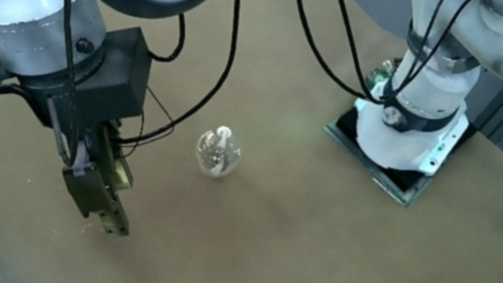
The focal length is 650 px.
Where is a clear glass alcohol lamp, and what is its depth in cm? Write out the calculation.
Pixel: (216, 156)
Opposite edges: (212, 130), (226, 174)
Apparent span = sqrt((226 - 212)**2 + (174 - 130)**2) = 46 px
Real span ~ 7.7 cm
Depth = focal length * real span / apparent span = 650 * 7.7 / 46 = 108.8 cm
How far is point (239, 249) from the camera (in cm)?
102.5
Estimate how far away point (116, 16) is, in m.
1.22
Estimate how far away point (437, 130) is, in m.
1.04
